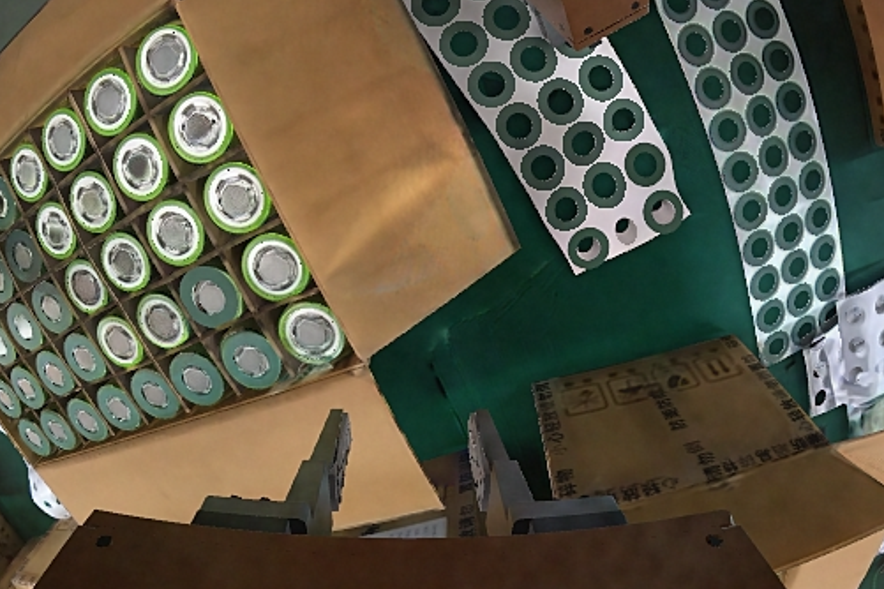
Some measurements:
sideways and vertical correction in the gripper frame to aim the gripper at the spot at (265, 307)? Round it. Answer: The in-plane displacement from the gripper axis to the spot at (265, 307) amounts to 7 centimeters to the left and 3 centimeters up.
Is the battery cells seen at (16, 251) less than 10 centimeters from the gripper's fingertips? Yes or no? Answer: No
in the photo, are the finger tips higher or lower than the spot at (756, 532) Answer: In the photo, the finger tips appear higher than the spot at (756, 532).
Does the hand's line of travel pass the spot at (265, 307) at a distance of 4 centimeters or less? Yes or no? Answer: No
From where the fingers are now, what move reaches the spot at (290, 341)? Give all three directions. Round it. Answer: Go 6 centimeters to the left, 1 centimeter up and 6 centimeters forward.
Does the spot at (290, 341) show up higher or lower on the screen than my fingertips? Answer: In the photo, the spot at (290, 341) appears higher than the fingertips.
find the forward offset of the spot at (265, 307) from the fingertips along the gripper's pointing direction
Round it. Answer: The spot at (265, 307): 6 centimeters.
